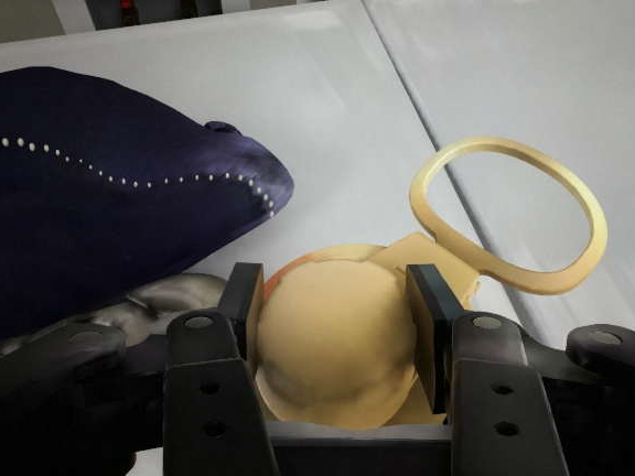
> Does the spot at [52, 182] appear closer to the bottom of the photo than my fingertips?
no
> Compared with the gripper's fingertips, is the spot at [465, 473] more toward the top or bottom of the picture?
bottom
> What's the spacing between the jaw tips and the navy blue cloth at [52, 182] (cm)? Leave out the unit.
30.1
